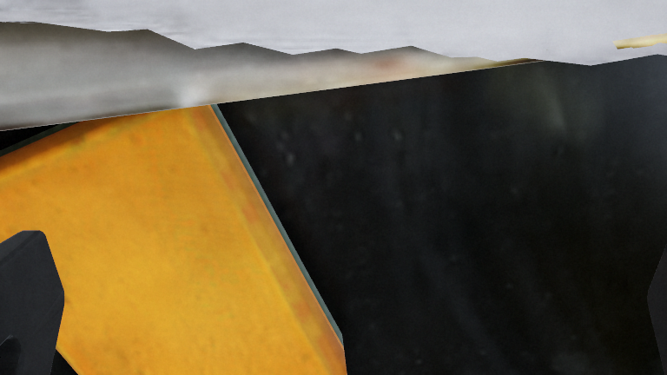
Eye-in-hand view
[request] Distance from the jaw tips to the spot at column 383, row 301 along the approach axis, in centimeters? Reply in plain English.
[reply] Along the gripper's pointing direction, the spot at column 383, row 301 lies ahead of the fingertips by 8.4 centimeters.
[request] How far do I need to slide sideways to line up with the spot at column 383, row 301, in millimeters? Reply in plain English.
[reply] Relative to the jaws, the side-to-side position of the spot at column 383, row 301 is 13 millimeters to the right.
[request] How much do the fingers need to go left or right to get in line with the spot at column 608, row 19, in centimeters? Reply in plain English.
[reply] To line the gripper up with the spot at column 608, row 19, it needs to move 5.2 centimeters to the right.
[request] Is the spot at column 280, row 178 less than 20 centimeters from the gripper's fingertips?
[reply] Yes.
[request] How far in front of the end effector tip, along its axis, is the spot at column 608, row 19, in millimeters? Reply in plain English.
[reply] In the gripper's forward direction, the gap from the tips to the spot at column 608, row 19 measures 59 millimeters.
